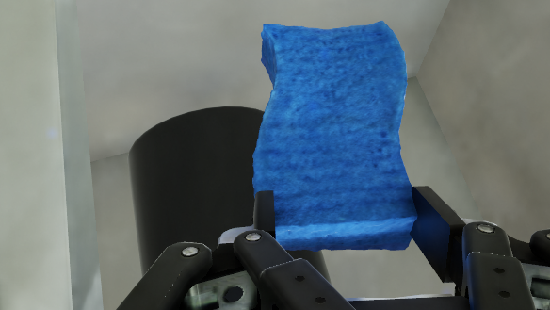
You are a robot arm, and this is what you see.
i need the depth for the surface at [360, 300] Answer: Estimated at 96 millimetres.
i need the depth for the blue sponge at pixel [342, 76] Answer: Estimated at 198 millimetres.
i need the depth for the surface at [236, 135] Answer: Estimated at 358 millimetres.
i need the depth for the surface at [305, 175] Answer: Estimated at 171 millimetres.
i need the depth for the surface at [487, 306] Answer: Estimated at 81 millimetres.
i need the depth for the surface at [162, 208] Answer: Estimated at 339 millimetres.
